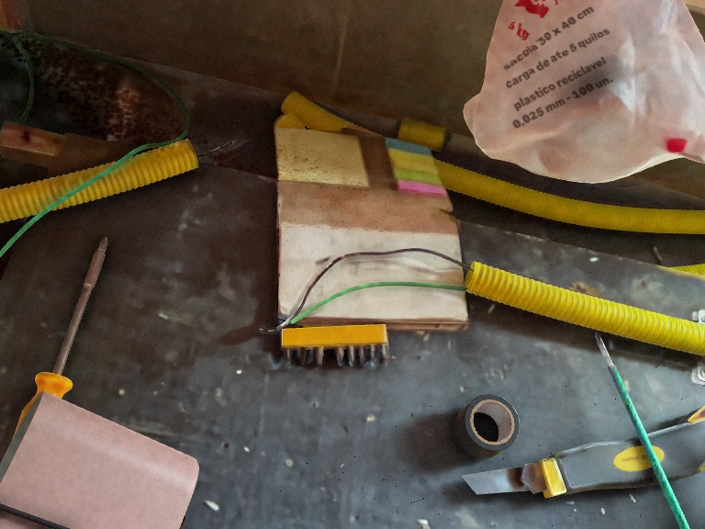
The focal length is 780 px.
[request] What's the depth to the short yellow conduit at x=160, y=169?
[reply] 23.6 inches
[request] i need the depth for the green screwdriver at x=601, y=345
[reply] 23.2 inches
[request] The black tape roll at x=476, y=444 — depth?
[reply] 21.1 inches
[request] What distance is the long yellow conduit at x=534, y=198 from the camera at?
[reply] 29.0 inches
